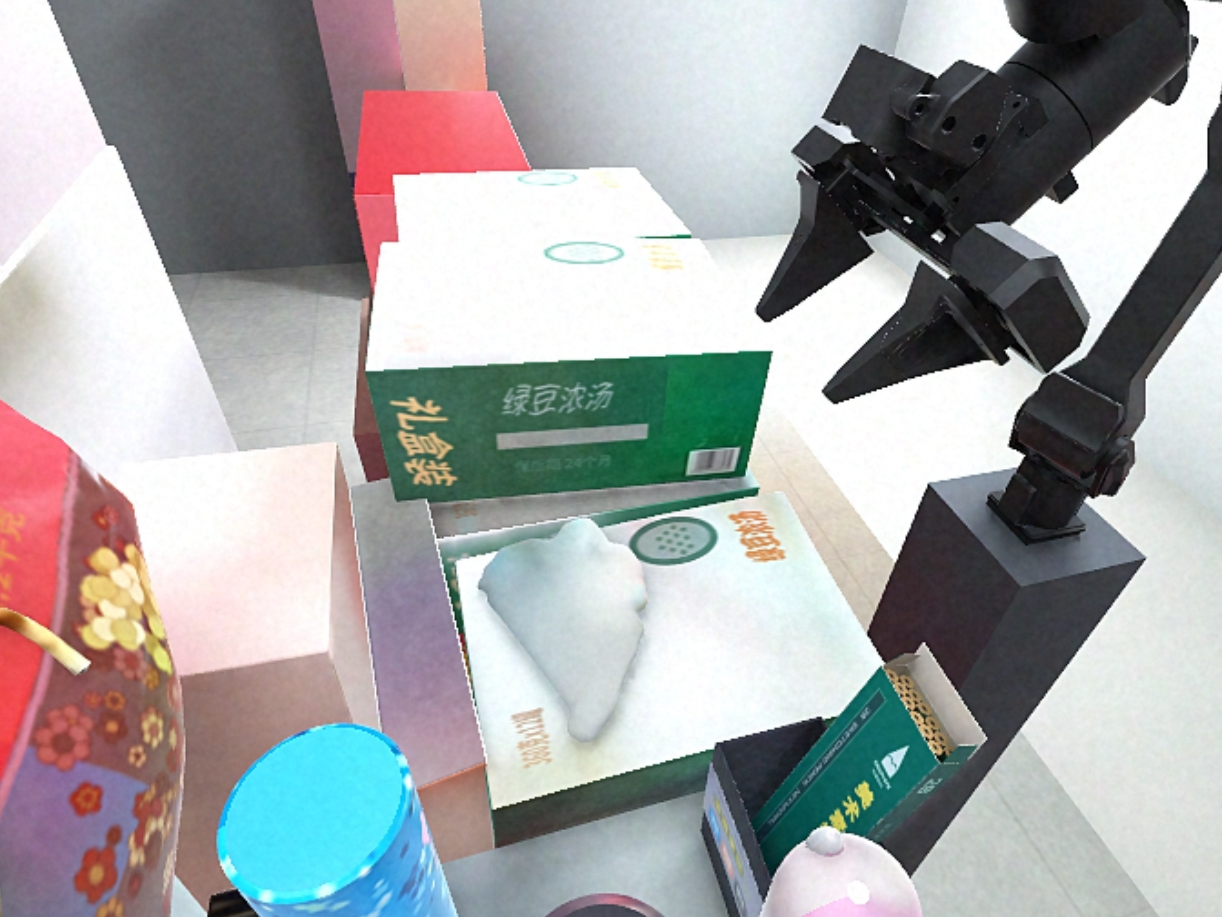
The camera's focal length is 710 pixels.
Give your best guess for how wide the green white carton at pixel (x=491, y=321) is. Give it in centimeters. Number only. 28.7
Which one is more in the foreground, the pale crumpled cloth or the blue speckled cylinder at pixel (x=326, y=890)? blue speckled cylinder
